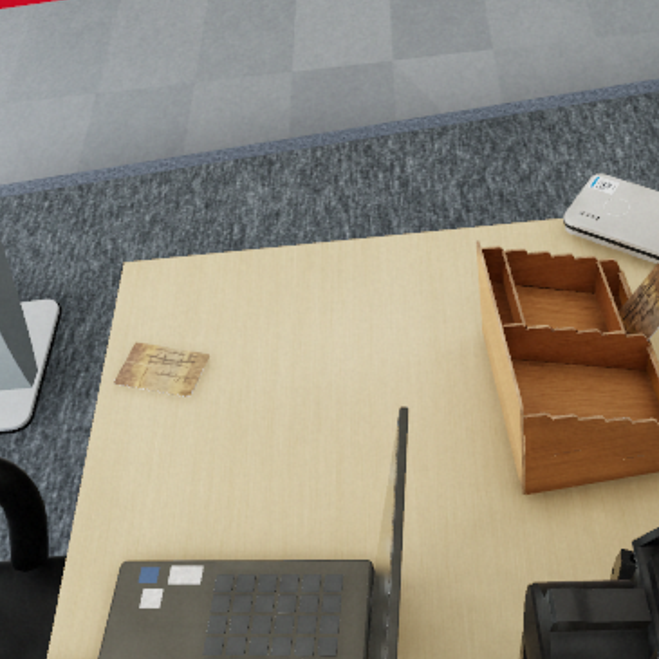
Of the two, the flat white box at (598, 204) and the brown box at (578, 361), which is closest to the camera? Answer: the brown box
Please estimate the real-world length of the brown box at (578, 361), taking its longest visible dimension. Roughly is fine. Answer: 21 centimetres
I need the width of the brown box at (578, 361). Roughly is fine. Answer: 14 centimetres
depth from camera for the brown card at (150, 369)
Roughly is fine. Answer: 104 centimetres
